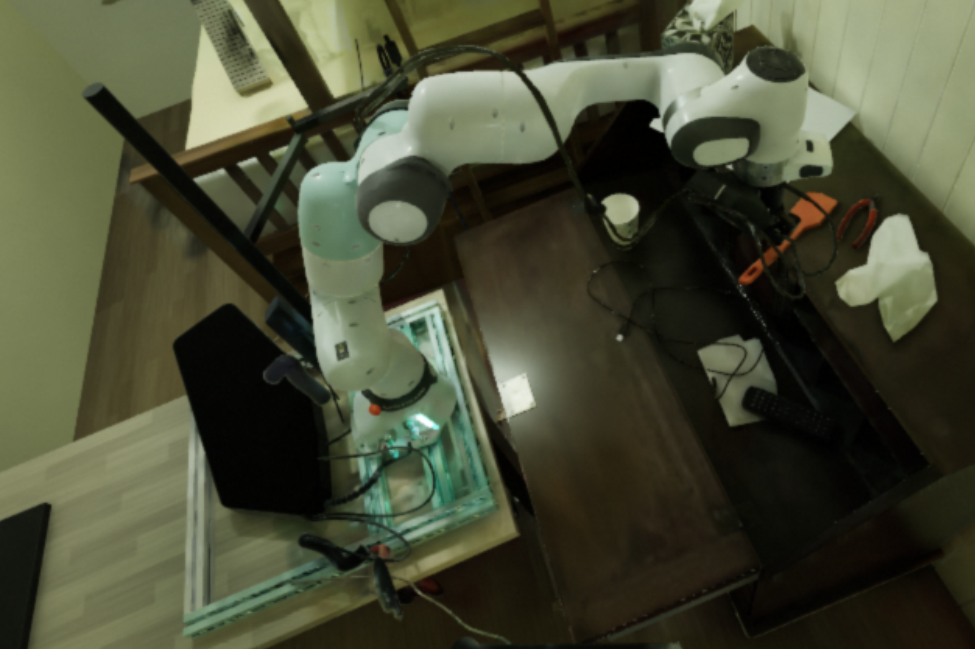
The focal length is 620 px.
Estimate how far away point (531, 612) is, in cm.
179.6
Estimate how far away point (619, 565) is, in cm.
107.8
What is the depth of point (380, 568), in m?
1.05
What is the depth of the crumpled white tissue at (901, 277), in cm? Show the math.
Real size ≈ 13.6 cm
Endpoints: (869, 252), (934, 304)
Size in the image = √((934 - 869)² + (304 - 252)²) = 83 px
Depth = focal length × real size / size in the image = 620 × 13.6 / 83 = 101.6 cm
